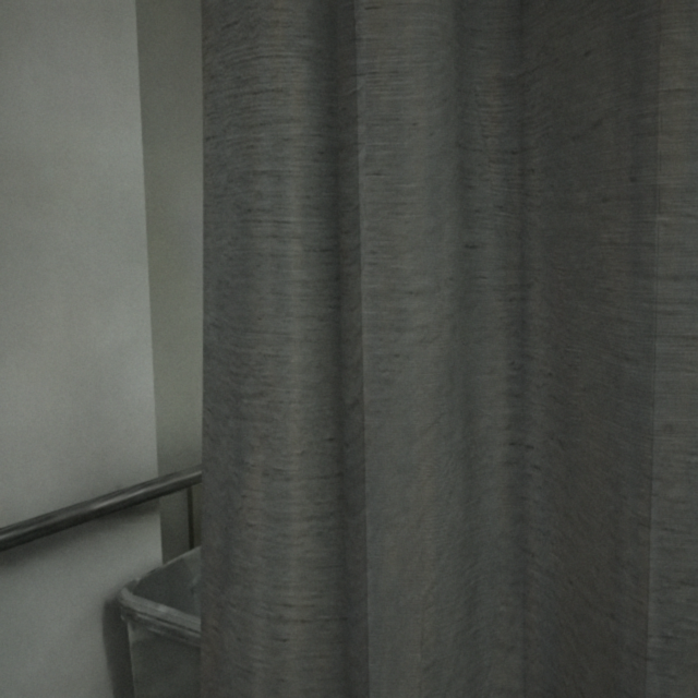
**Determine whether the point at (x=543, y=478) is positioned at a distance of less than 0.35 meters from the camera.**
No

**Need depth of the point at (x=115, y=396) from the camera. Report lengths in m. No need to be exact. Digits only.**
1.48

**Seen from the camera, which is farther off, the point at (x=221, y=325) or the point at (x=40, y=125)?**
point at (x=40, y=125)

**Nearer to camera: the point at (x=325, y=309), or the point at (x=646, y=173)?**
point at (x=646, y=173)

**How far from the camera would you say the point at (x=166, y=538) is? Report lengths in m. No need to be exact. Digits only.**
2.04

